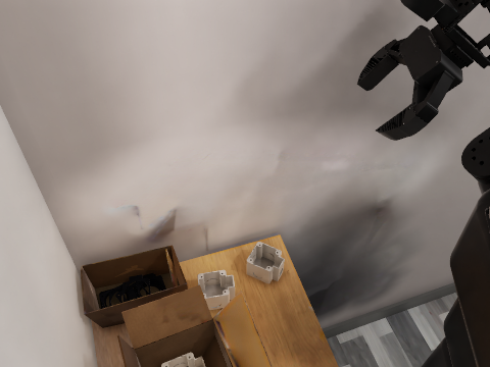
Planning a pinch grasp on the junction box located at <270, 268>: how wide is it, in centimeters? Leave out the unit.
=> 7.6
